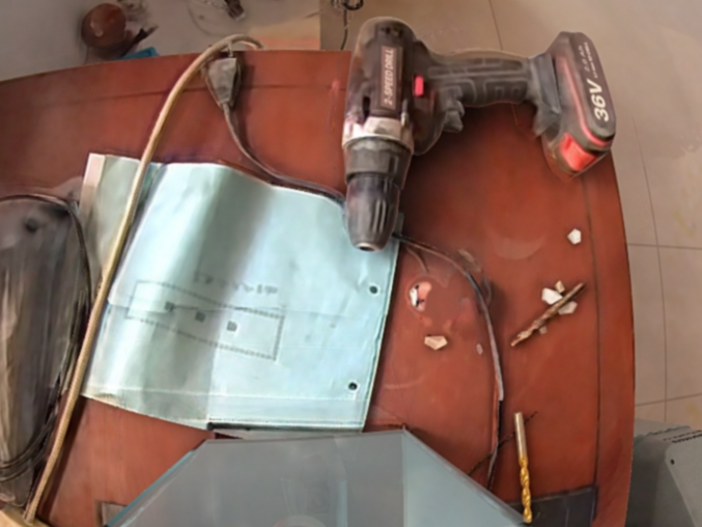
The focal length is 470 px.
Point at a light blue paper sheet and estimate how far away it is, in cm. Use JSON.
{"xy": [190, 303], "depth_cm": 33.0}
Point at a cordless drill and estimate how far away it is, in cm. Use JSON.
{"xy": [393, 84], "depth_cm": 30.5}
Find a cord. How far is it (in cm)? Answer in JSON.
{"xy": [227, 72], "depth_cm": 35.4}
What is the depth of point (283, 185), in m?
0.349
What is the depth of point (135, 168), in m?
0.349
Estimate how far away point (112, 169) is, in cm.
34.8
